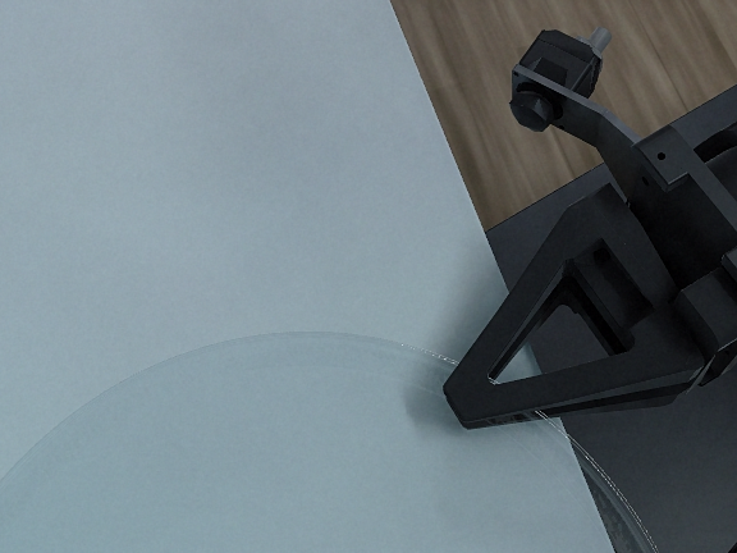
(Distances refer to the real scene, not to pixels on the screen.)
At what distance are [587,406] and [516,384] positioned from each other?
31 millimetres

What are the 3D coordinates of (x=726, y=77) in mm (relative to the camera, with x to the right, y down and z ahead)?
(518, -288, 1271)

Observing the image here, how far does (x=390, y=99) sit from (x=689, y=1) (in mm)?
1115

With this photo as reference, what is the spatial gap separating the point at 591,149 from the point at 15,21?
3.122 feet

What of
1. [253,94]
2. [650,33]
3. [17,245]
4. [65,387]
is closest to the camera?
[65,387]

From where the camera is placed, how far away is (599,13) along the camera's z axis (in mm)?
1335

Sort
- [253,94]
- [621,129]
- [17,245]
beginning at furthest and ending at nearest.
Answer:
1. [253,94]
2. [17,245]
3. [621,129]

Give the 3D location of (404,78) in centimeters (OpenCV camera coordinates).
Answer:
(1.6, -8.6, 38.8)

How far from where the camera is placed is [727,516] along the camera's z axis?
78.8cm

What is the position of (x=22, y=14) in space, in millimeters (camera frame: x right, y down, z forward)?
(-161, -122, 417)

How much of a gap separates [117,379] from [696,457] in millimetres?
631

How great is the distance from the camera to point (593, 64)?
12.97 inches

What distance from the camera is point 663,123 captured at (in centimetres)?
124.6

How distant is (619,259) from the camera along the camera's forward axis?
0.930ft

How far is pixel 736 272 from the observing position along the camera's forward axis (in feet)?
0.834

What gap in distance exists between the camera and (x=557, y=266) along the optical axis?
0.293 metres

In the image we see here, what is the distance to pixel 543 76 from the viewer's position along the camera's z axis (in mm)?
332

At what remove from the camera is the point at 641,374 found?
10.83 inches

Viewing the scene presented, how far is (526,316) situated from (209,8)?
0.220 m

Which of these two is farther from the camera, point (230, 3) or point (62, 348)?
point (230, 3)

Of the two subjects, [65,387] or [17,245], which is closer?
[65,387]

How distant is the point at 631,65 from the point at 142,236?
3.555 feet

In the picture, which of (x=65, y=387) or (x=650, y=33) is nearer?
(x=65, y=387)
